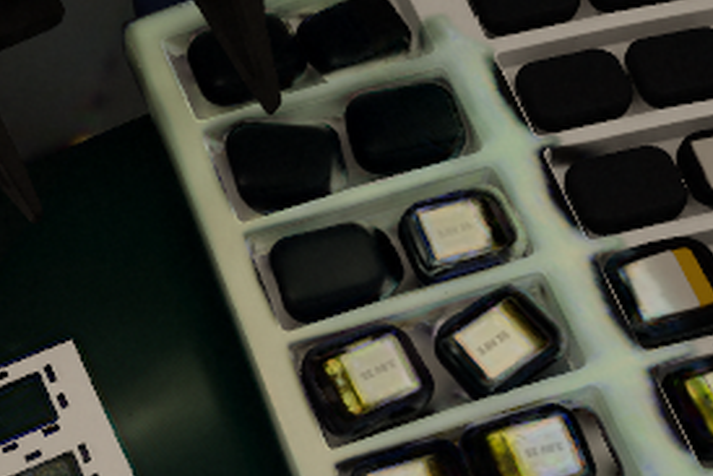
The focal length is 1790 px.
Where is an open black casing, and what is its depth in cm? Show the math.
Location: (352, 365)
Edges: (309, 401), (421, 357)
Size in pixels = √((421 - 309)² + (401 - 357)²) = 120 px
True size ≈ 5.0 cm
Depth = focal length × true size / size in pixels = 1790 × 5.0 / 120 = 74.6 cm
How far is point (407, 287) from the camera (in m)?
0.775
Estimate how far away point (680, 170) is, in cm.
80.1
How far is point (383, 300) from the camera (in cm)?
75.7
